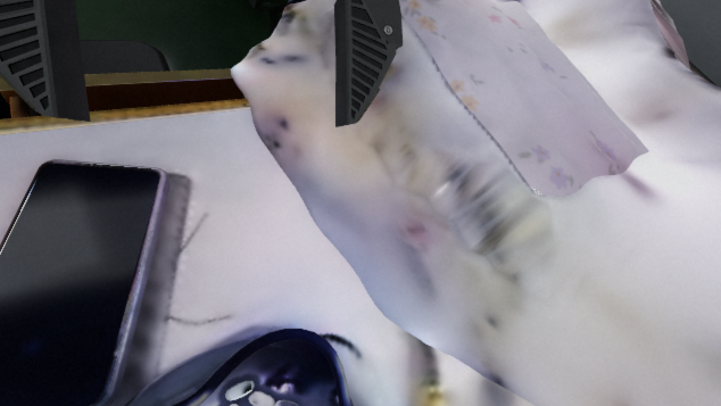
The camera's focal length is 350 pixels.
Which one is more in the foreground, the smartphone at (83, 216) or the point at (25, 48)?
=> The point at (25, 48).
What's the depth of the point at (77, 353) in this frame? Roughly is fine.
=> 22 centimeters.
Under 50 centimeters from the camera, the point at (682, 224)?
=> Yes.
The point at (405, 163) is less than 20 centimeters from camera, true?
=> No.
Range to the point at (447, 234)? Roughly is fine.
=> 30 centimeters.
